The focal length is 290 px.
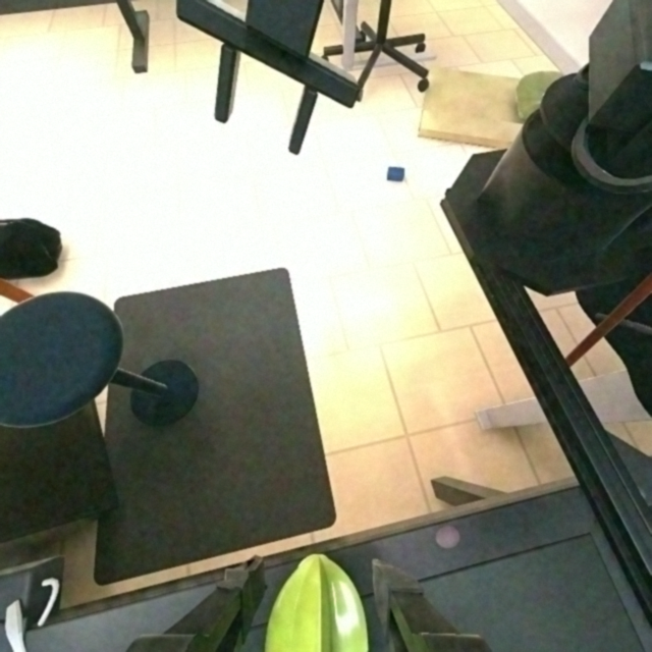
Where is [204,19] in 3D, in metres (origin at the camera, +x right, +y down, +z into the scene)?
(-0.061, -0.154, 0.144)

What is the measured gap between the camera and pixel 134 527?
822 mm

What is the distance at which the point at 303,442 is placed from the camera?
90.5 centimetres

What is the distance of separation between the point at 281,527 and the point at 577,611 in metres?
0.819

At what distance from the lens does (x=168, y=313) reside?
1.081m

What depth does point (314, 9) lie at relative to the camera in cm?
13.2

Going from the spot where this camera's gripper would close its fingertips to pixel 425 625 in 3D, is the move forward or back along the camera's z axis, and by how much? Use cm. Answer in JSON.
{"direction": "back", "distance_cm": 5.0}

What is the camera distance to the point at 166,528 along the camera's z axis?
0.821 m

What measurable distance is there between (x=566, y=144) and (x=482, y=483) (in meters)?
0.959

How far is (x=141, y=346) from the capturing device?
1.030 m

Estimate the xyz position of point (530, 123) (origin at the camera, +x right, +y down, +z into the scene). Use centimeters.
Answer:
(14.9, -14.7, 20.9)

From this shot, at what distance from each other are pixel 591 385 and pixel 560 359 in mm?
493

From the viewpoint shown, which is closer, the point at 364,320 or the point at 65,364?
the point at 65,364

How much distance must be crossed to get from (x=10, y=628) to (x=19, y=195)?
1850 mm

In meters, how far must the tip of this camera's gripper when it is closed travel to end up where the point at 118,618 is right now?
0.126

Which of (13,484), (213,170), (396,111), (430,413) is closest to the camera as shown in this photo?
(13,484)

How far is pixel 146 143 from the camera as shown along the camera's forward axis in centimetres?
144.4

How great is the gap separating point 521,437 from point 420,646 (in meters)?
1.039

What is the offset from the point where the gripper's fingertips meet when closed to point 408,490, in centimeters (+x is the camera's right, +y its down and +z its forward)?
(24.8, 36.3, 70.3)

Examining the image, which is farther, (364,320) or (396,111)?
(396,111)

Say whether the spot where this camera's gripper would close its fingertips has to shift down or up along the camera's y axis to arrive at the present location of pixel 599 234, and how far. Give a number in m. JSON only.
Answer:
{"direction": "up", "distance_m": 0.191}

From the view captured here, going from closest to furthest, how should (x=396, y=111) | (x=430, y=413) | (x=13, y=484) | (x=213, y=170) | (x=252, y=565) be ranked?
(x=252, y=565)
(x=13, y=484)
(x=430, y=413)
(x=213, y=170)
(x=396, y=111)

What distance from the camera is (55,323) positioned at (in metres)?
0.554

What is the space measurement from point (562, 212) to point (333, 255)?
40.01 inches

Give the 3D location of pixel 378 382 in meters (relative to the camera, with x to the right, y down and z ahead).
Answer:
(0.179, 0.193, 0.977)

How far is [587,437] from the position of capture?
18.4cm

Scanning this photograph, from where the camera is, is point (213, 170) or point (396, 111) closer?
point (213, 170)
